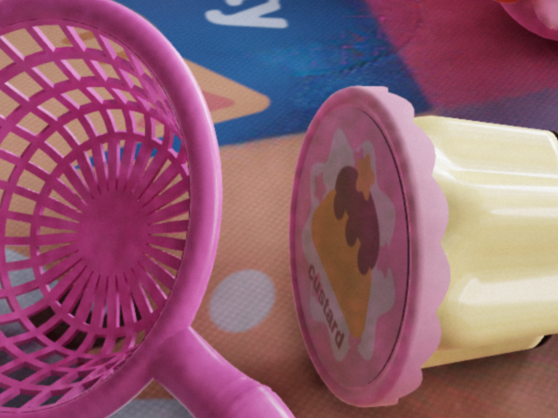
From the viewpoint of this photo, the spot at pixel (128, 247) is 25.6 centimetres away.
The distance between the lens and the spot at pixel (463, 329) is 22.0 centimetres.
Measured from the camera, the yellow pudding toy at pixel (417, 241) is 20.6 centimetres away.
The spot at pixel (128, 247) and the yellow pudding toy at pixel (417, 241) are 7.2 centimetres apart.
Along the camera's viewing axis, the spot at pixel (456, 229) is 21.5 centimetres out.
